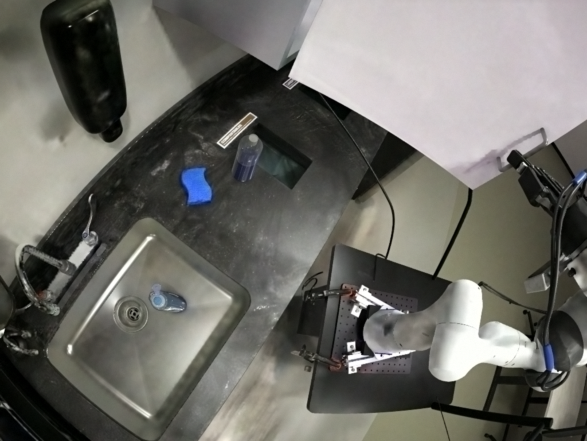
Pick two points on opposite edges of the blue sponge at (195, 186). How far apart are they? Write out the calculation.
Actual span ≈ 6.6 cm
Opposite edges: (185, 189), (208, 183)
Apparent span = sqrt((208 - 185)^2 + (189 - 183)^2) = 24 px
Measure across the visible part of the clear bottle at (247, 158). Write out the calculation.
Actual span ≈ 6.1 cm
Opposite edges: (236, 155), (257, 162)
Apparent span = sqrt((257 - 236)^2 + (162 - 155)^2) = 22 px
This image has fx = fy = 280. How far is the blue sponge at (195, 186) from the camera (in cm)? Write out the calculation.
Depth = focal length * actual span / apparent span = 280 * 6.6 / 24 = 77.0 cm
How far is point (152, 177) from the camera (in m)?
0.739
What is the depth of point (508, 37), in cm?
21.1
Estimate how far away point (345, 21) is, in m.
0.287
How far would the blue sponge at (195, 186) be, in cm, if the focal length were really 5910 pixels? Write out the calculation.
Depth = focal length * actual span / apparent span = 5910 * 6.6 / 24 = 1625.2 cm
